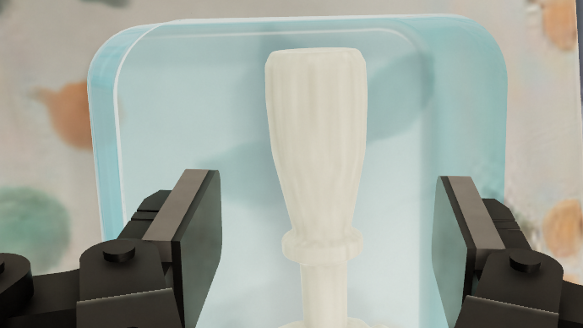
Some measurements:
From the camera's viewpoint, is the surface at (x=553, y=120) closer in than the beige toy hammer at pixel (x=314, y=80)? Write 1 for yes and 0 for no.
0
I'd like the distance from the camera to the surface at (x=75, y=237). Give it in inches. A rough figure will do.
9 inches
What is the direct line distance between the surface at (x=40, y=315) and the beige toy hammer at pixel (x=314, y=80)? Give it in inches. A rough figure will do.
4 inches
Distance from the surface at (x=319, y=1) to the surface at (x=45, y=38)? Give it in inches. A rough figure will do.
3 inches
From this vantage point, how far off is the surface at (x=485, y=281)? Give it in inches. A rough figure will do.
4 inches
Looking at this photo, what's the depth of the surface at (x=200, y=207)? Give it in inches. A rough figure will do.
5 inches
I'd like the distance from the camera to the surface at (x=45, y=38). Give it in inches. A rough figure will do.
9 inches
